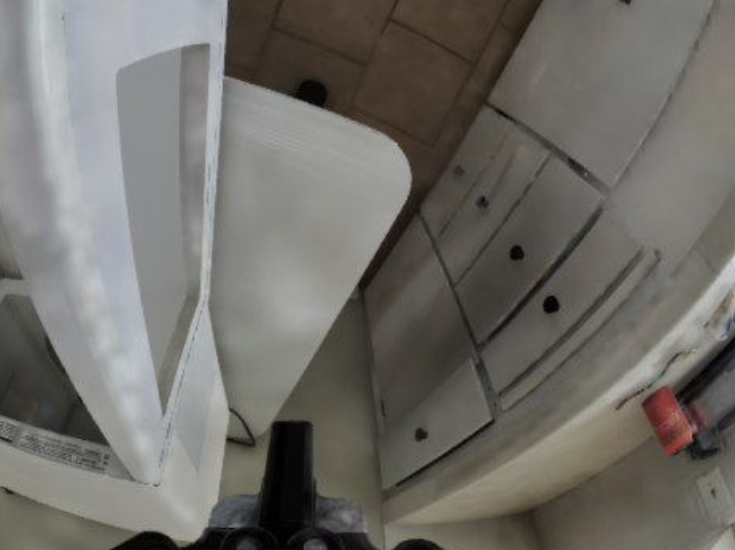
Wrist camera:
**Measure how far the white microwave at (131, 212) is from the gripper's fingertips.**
roughly 14.9 cm

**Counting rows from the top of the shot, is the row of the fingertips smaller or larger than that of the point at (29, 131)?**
The row number is larger for the fingertips.

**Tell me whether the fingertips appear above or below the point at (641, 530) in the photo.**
The fingertips appear above the point at (641, 530) in the photo.

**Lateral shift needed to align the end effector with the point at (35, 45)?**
Should be 8.4 cm left.

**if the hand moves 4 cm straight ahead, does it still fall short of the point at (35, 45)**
nope

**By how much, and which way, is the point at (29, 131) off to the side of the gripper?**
It's 9.5 cm left.

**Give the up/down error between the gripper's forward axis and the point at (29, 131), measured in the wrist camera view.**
Around 9.7 cm up, I think.

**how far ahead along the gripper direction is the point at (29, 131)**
Approximately 2.8 cm.

